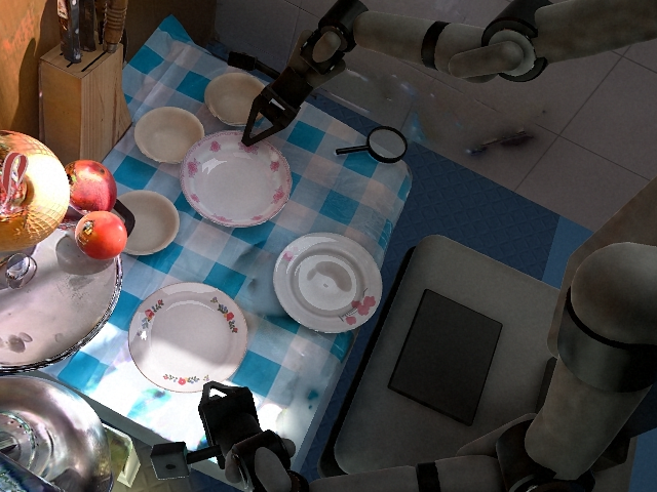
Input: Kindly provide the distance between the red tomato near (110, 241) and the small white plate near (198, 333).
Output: approx. 198 millimeters
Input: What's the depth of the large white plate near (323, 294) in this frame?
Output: approx. 1107 millimeters
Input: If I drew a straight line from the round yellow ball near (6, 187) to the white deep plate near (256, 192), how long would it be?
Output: approx. 408 millimeters
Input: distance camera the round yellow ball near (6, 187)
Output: approx. 833 millimeters
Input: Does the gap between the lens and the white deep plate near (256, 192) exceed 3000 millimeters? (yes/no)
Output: no
